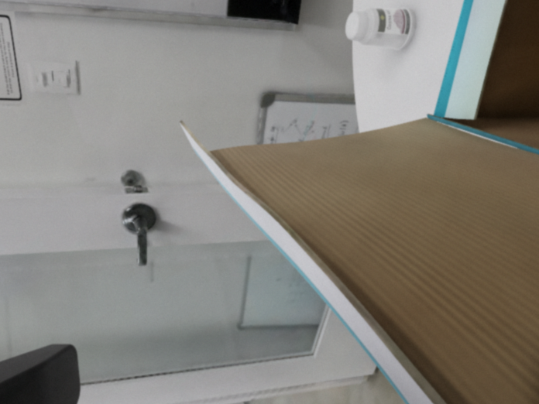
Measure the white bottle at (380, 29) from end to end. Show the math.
Physical size ≈ 7.9 cm
Edges: (345, 29), (415, 29)
Size in the image = 415 − 345 = 70 px
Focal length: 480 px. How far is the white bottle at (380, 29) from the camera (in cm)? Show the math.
Distance = focal length × physical size / size in the image = 480 × 7.9 / 70 = 54.2 cm
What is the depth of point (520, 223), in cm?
16.1
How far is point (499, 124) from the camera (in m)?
0.285
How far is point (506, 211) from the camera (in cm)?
17.0
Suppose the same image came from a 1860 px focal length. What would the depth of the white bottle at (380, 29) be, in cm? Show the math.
Distance = focal length × physical size / size in the image = 1860 × 7.9 / 70 = 209.9 cm
